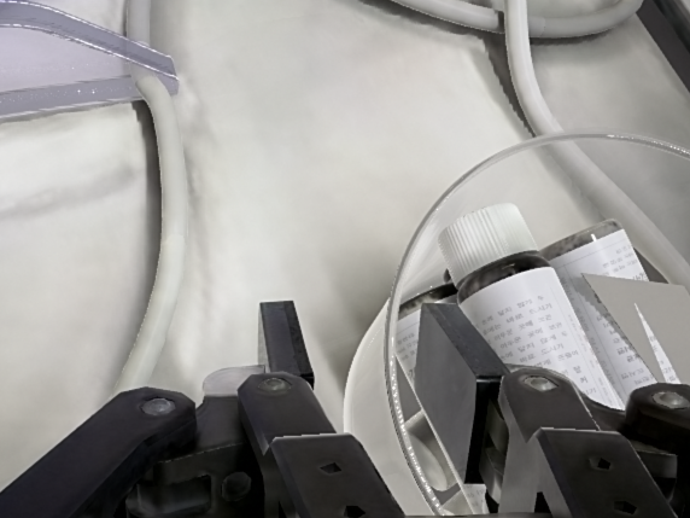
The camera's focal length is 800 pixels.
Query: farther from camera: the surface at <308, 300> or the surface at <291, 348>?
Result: the surface at <308, 300>
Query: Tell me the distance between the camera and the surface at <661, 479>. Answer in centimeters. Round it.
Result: 13 cm
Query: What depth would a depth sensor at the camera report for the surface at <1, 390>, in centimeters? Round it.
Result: 22 cm
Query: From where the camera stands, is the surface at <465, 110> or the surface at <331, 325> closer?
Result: the surface at <331, 325>
